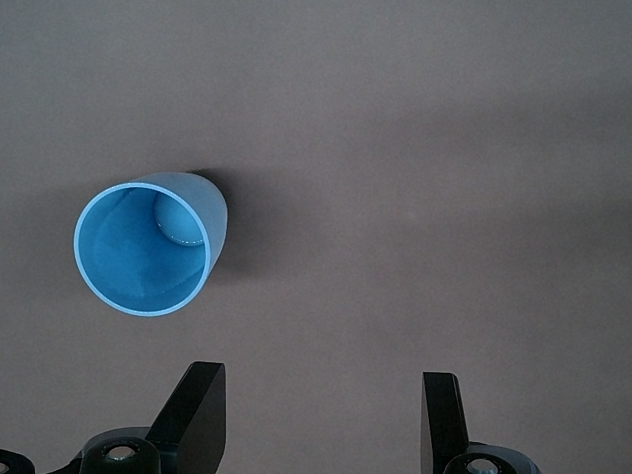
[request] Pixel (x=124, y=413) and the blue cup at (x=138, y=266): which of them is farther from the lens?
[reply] pixel (x=124, y=413)
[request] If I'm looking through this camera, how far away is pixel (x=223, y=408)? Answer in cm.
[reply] 16
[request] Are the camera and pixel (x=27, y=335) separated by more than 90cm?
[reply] no
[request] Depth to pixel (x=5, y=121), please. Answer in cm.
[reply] 51
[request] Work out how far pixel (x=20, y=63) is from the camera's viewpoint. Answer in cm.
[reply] 50
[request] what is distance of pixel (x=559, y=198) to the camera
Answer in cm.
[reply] 49
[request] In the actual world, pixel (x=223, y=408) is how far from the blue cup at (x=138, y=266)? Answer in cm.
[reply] 33
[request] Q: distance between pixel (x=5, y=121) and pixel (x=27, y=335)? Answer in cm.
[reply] 16
